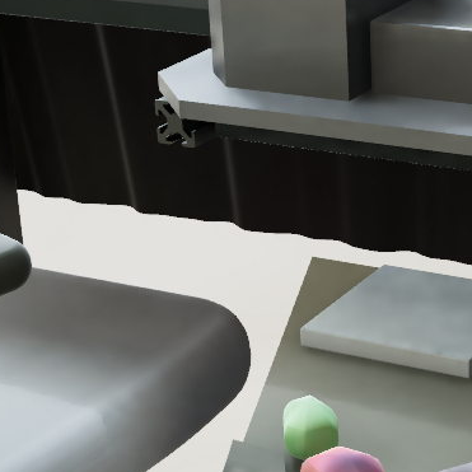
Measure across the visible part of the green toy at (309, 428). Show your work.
Physical size ≈ 2.8 cm
Edge pixels: (284, 428), (338, 428)
Apparent size = 338 - 284 = 54 px
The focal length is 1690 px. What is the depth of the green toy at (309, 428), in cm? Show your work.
Depth = focal length * physical size / apparent size = 1690 * 2.8 / 54 = 87.6 cm
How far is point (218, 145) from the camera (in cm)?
204.7
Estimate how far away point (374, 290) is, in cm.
104.8
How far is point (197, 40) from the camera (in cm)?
200.4
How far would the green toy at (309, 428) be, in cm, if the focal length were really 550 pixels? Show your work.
Depth = focal length * physical size / apparent size = 550 * 2.8 / 54 = 28.5 cm
